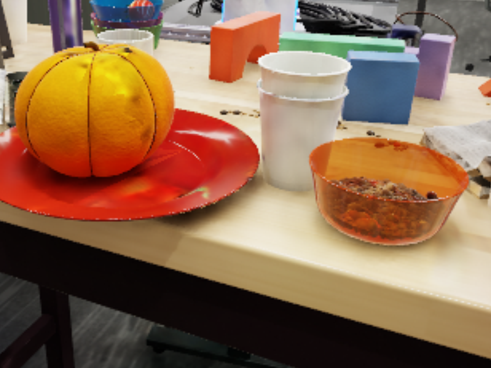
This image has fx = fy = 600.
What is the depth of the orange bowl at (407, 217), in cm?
44.1
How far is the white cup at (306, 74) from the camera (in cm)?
49.3
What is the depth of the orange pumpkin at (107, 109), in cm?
51.8
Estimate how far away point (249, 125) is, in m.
0.68
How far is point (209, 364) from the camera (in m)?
1.69
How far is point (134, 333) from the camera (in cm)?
180.4
